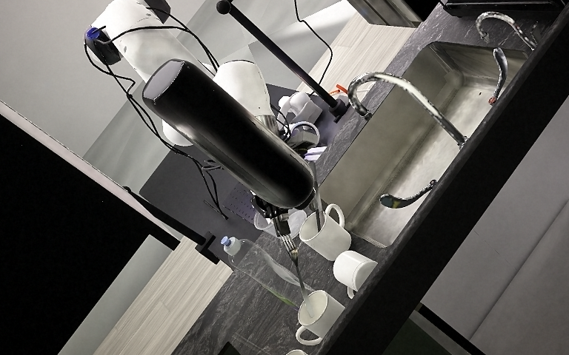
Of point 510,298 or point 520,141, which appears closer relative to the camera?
point 520,141

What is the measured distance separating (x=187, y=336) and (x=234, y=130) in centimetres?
88.7

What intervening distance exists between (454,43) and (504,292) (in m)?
0.841

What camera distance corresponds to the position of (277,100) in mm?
2724

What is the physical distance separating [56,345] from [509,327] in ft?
4.823

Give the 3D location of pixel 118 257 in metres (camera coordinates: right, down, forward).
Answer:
(-0.251, 0.120, 1.199)

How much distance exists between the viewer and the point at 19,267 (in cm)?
113.9

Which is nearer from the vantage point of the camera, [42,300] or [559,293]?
[42,300]

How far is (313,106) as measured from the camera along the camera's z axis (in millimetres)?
2371

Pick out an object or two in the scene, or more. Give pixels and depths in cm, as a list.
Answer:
- clear bottle [275,282]: 156.1 cm
- tap spout [451,130]: 151.9 cm
- fork [293,254]: 150.6 cm
- curved dark handle [387,201]: 154.9 cm
- white mug [328,245]: 168.5 cm

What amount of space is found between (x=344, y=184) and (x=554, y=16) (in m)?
0.640

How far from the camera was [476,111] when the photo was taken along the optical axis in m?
1.934

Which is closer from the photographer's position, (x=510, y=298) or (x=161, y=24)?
(x=161, y=24)

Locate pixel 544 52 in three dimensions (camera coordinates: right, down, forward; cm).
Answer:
(48.0, -23.2, 146.6)

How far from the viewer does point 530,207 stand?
7.680 feet

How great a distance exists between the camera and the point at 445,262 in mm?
1468

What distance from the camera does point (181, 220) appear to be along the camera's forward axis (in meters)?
2.703

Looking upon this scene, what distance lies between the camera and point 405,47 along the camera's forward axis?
80.99 inches
